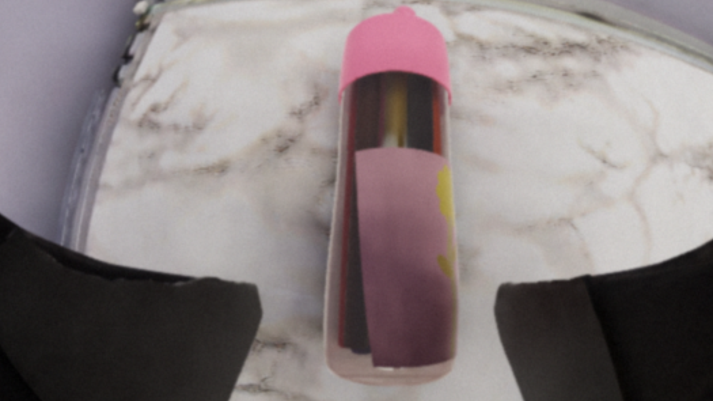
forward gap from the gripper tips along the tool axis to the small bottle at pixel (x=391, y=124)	1 inch
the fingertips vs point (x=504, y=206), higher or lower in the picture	lower
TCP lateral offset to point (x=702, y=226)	7 inches to the right
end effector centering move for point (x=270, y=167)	2 inches to the left, then 0 inches up
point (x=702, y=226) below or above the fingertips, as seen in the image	above
